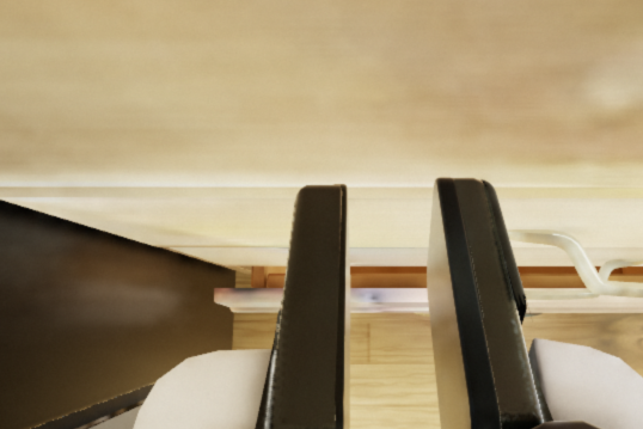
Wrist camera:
Operator: How far would my fingertips travel in a straight line to get to the point at (46, 189)? A rough figure will do.
Robot: 10 cm.
Operator: What's the forward offset of the point at (625, 222) from the fingertips along the tool axis? A rough figure will do.
Robot: 9 cm.
Operator: Which direction, left or right, aligns the end effector with the point at (625, 222)?
Robot: Right.
